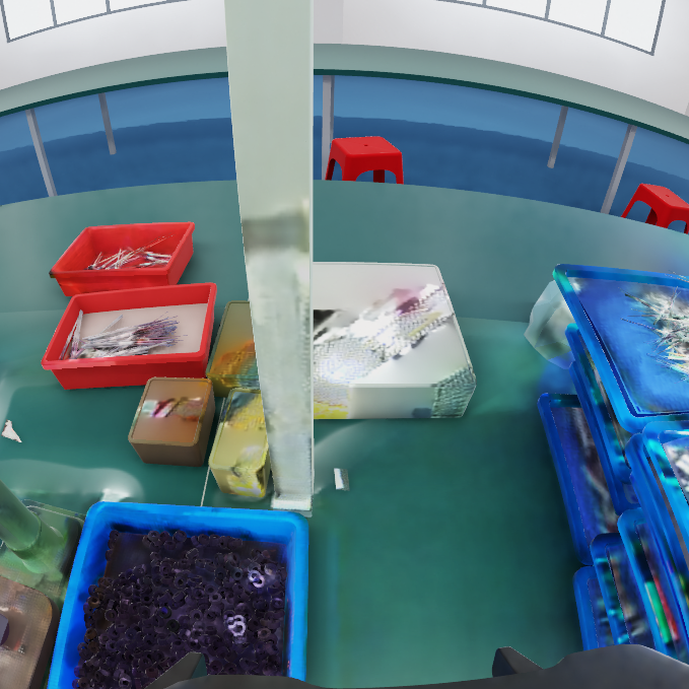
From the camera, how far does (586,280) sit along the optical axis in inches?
18.23

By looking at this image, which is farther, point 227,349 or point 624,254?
point 624,254

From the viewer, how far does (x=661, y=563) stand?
292mm

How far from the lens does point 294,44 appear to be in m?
0.184

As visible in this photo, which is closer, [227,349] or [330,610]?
[330,610]

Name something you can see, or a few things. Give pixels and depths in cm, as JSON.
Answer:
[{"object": "blue tray", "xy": [93, 556], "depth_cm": 35.6}]

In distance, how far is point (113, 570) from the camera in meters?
0.365

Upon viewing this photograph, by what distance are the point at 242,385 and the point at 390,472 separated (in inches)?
7.44

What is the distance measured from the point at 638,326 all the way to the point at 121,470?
0.555 metres

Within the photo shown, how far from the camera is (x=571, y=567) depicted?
0.397 meters

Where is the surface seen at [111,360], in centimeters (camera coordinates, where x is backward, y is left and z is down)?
(-49.8, 26.7, 1.3)

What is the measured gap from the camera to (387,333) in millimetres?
547

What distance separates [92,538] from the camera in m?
0.363

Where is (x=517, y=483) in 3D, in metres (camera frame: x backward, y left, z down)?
(-0.470, -0.187, 0.145)

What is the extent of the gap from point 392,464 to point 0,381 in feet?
1.781

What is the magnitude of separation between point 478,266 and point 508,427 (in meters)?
0.339

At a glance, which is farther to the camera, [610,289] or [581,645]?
[610,289]

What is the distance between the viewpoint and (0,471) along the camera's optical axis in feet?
1.440
